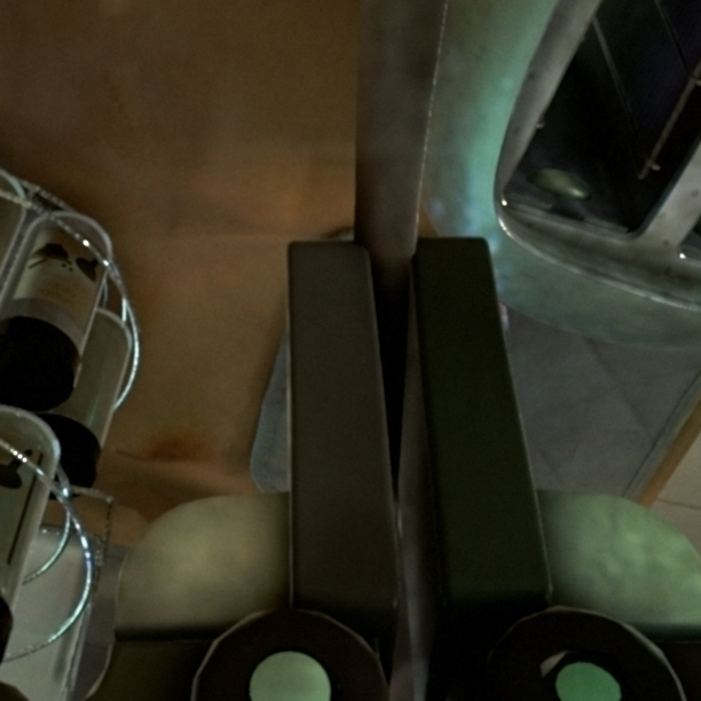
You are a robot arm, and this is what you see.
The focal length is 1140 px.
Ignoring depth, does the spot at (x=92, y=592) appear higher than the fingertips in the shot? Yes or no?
No.
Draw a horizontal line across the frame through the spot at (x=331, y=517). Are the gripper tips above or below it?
Above.
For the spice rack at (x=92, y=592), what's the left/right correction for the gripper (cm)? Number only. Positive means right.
-8.4
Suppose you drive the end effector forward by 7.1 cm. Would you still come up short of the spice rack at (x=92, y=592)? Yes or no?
Yes.
